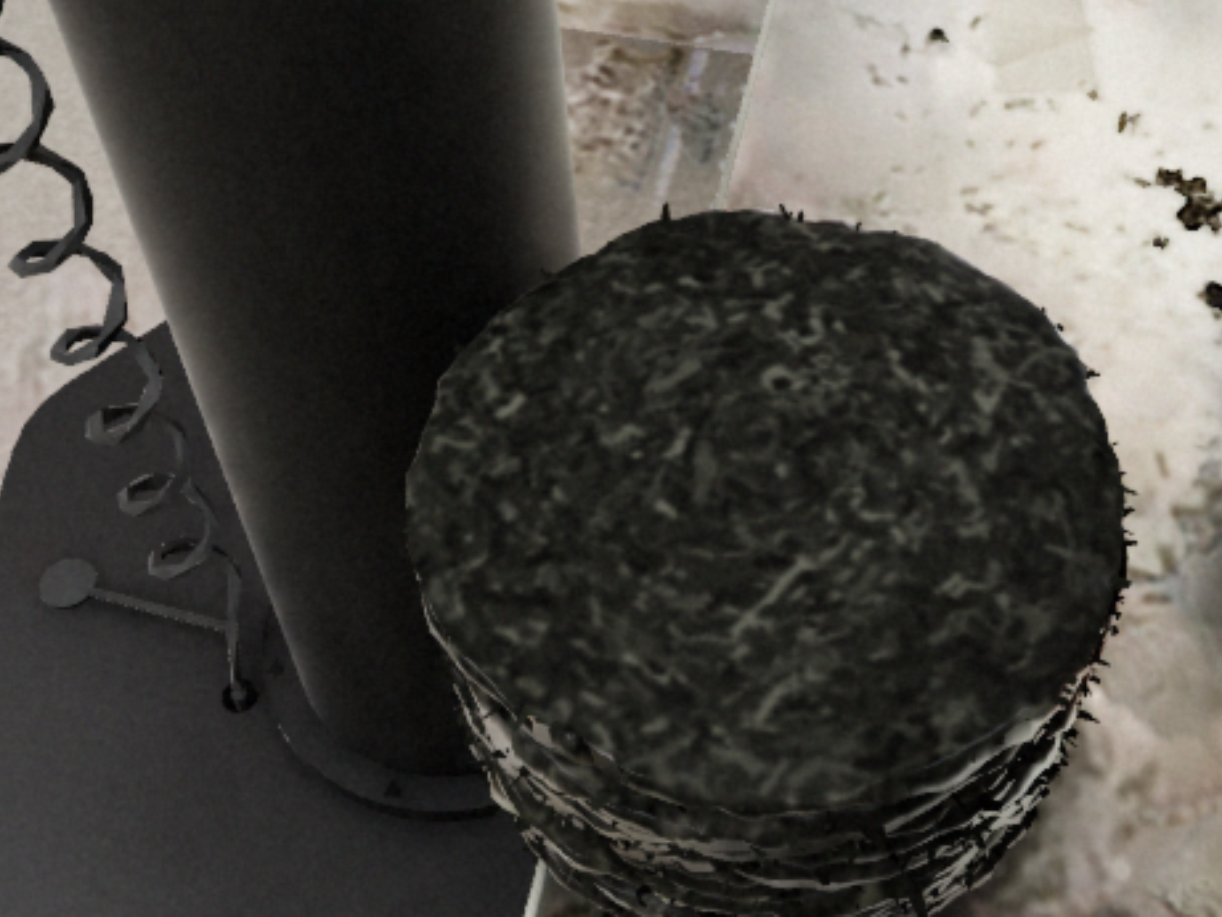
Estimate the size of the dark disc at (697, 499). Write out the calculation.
Real size ≈ 20.7 cm
Edges: (421, 435), (1112, 597)
Size in pixels = √((1112 - 421)² + (597 - 435)²) = 710 px
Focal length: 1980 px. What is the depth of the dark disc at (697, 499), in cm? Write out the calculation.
Depth = focal length × real size / size in pixels = 1980 × 20.7 / 710 = 57.7 cm
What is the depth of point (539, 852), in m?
0.632
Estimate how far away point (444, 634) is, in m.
0.555
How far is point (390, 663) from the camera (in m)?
0.839
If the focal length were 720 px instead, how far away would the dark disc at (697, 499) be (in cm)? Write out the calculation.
Depth = focal length × real size / size in pixels = 720 × 20.7 / 710 = 21.0 cm
